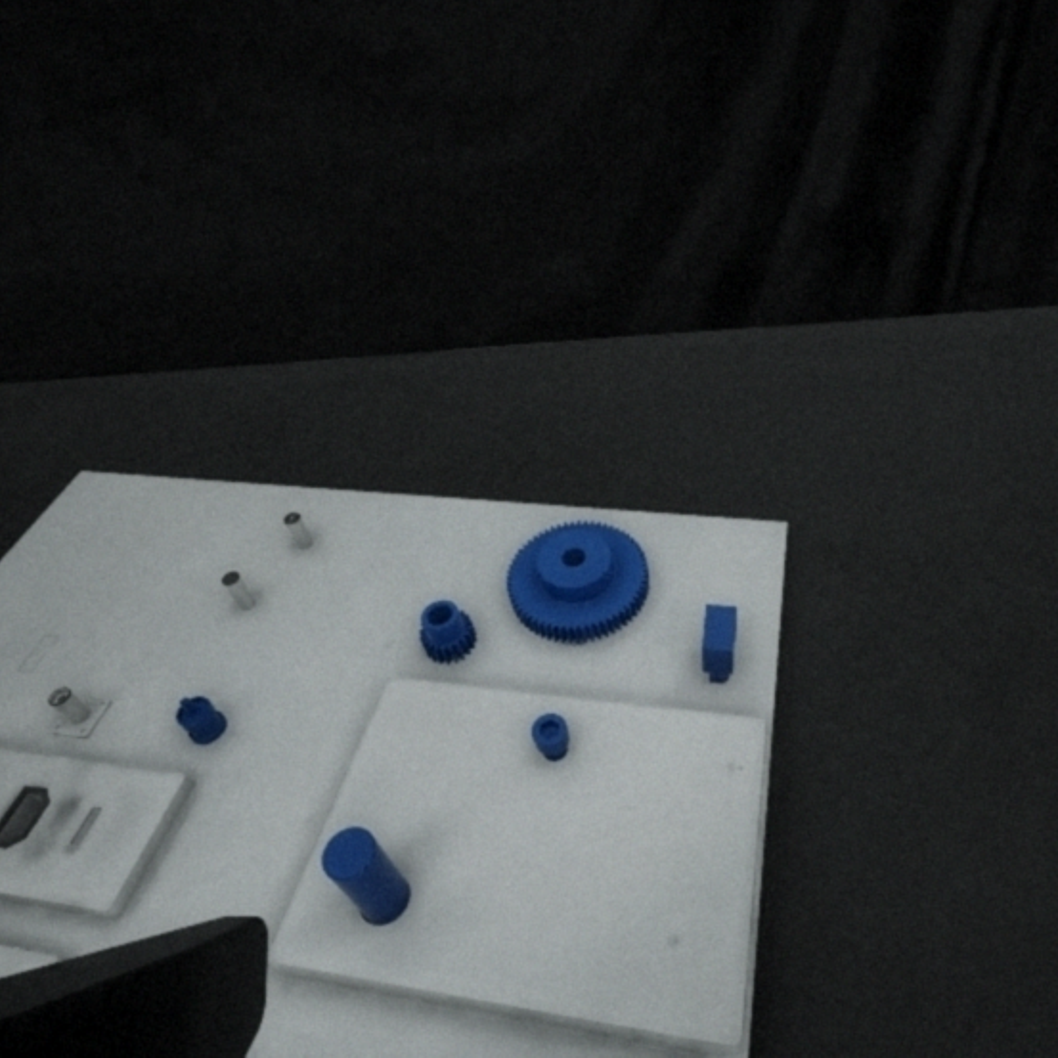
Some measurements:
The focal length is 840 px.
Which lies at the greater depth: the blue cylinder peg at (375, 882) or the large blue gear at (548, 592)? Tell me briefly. Looks like the large blue gear.
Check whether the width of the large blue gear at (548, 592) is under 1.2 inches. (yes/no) No
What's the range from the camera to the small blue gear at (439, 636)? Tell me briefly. Looks like 14 inches.
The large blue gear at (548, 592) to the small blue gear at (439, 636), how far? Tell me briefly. Close to 2 inches.
